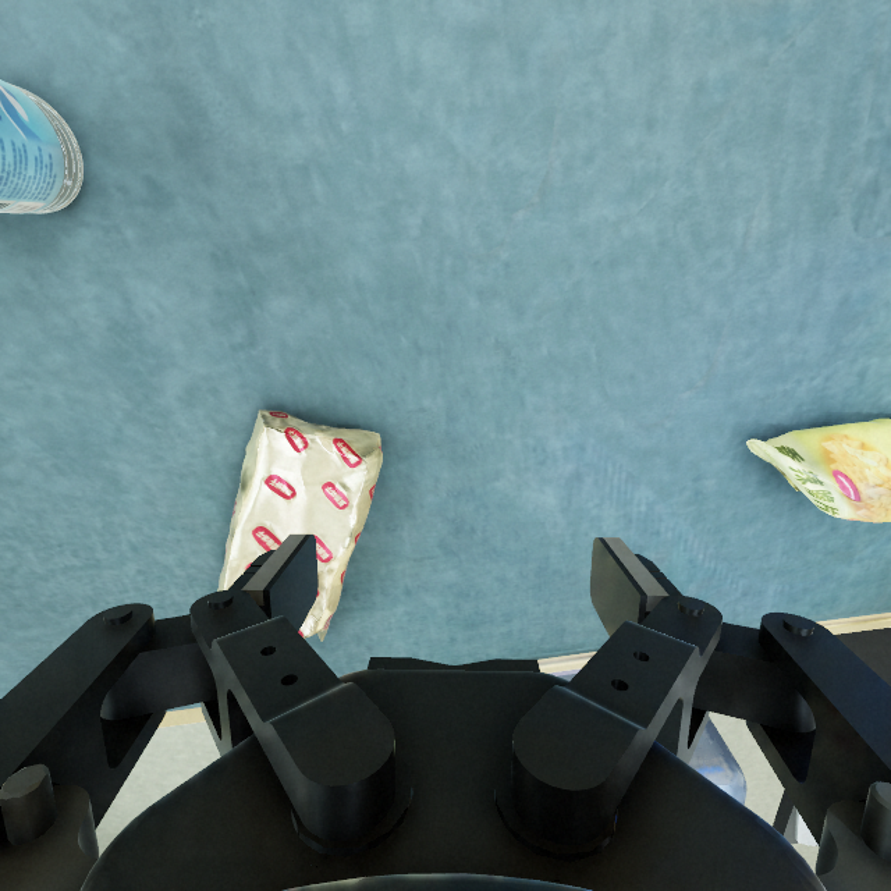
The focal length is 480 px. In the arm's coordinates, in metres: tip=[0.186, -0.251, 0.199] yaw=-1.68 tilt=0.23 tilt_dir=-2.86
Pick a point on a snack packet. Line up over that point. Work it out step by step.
Snack packet: pixel (862, 448)
Where the gripper would land: (431, 399)
Gap right in the image ~ 0.262 m
Gap up in the image ~ -0.027 m
Image right, in the arm's axes = (cos(yaw), sin(yaw)) = (cos(-1.68), sin(-1.68)) = (-0.109, -0.994)
Image up, in the arm's axes = (-sin(yaw), cos(yaw)) = (0.994, -0.109)
Move = gap right * image right + gap up * image up = 0.262 * (-0.109, -0.994) + (-0.027) * (0.994, -0.109) = (-0.055, -0.257) m
New position = tip + move = (0.186, -0.251) + (-0.055, -0.257) = (0.131, -0.508) m
Distance to move = sqrt((-0.055)**2 + (-0.257)**2) = 0.263 m
Lined up already (within 0.02 m)? 0.263 >= 0.02, so no
